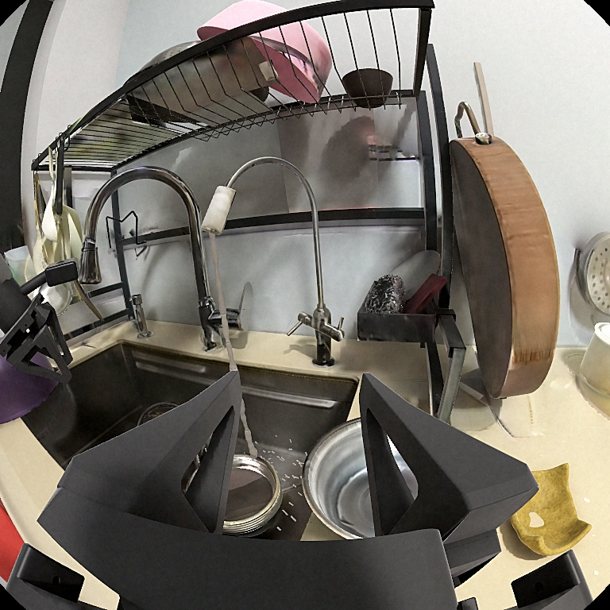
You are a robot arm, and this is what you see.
* **Aim at the round wooden chopping board near (506, 251) image vertical direction:** Up
* **in-plane offset from the tool axis to the black dish rack near (211, 43):** 10.8 cm to the left, 26.1 cm up
* **left-right and up-down from the tool axis to the tap spout near (219, 212):** 9.4 cm to the left, 4.2 cm up
